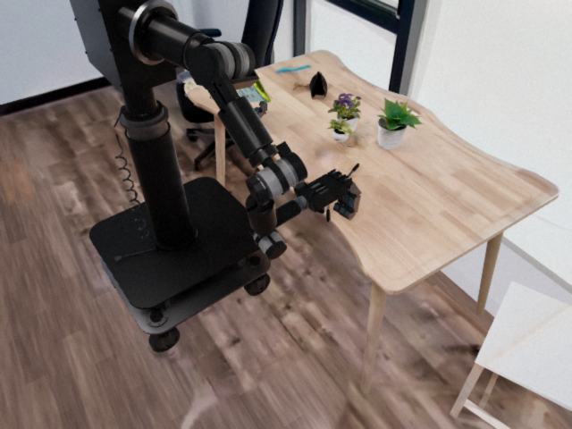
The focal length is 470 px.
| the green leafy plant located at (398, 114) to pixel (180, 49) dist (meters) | 0.93 |
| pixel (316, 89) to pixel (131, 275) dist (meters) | 1.11 |
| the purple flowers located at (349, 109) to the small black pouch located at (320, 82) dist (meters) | 0.32 |
